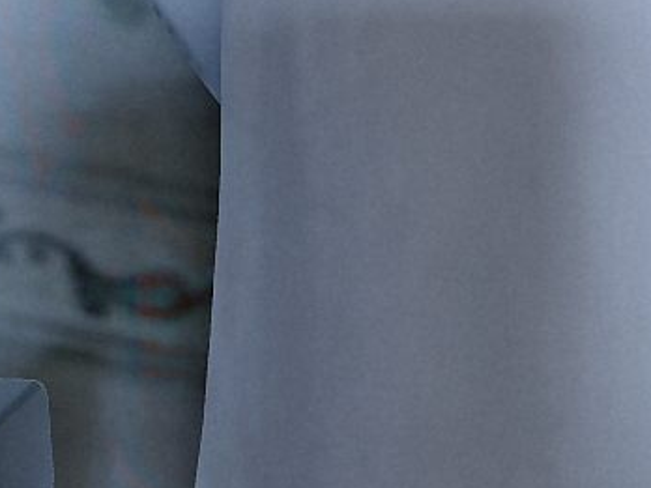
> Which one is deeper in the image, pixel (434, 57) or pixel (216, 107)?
Pixel (216, 107).
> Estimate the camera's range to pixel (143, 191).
13 cm.
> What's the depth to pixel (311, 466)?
11 cm.
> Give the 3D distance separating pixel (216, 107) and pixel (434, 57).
3 cm.
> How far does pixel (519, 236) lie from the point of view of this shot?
10 cm.
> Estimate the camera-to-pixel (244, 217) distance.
11 cm.
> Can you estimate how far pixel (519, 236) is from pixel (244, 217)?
2 cm.
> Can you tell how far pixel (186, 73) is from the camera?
13 cm.
